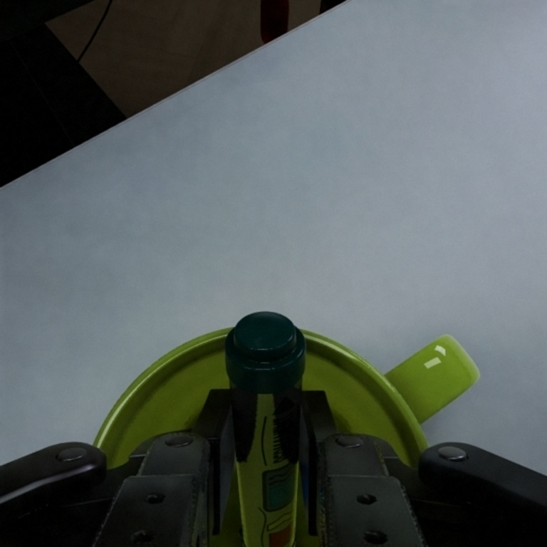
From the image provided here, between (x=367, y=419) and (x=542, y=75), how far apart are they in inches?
9.18

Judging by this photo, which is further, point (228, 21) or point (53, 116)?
point (228, 21)

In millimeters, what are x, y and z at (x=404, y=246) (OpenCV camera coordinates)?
(64, -13, 246)

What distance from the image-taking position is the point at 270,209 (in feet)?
0.834

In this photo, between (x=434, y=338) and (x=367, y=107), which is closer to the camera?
(x=434, y=338)

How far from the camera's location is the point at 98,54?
47.92 inches

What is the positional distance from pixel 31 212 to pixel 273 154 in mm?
126

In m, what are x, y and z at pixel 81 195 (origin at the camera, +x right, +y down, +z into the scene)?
(-0.098, -0.040, 0.258)

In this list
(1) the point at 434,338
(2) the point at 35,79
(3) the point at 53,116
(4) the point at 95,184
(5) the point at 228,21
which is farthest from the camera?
(5) the point at 228,21

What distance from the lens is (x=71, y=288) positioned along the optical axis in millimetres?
240

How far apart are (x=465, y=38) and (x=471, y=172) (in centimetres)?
9.1

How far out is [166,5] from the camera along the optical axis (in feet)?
4.173

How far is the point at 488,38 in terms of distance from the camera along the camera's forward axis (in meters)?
0.294

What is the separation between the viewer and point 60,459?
0.090 metres

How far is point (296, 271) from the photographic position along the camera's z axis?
0.242m

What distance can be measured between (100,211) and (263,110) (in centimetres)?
10.2

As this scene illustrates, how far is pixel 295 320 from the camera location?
0.233m
